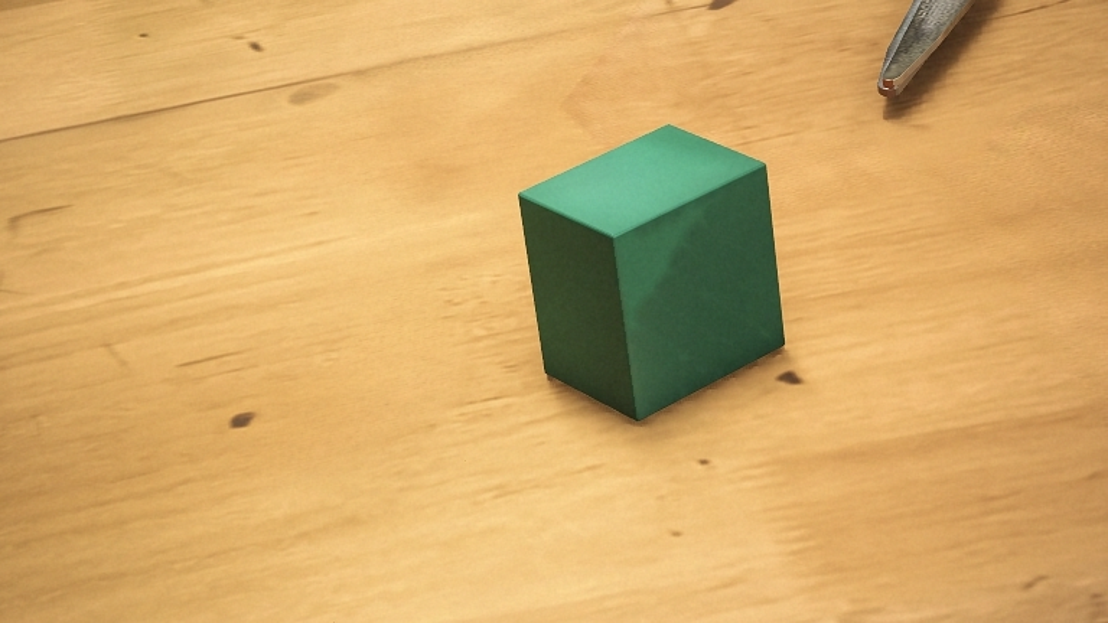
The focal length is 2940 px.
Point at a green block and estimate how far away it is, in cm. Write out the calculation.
Location: (644, 240)
Endpoints: (635, 138), (675, 402)
Size in the image = √((675 − 635)² + (402 − 138)²) = 267 px
Actual size ≈ 4.5 cm
Depth = focal length × actual size / size in the image = 2940 × 4.5 / 267 = 49.6 cm
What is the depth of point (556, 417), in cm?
48.4
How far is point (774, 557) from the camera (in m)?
0.439
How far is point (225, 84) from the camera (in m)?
0.625
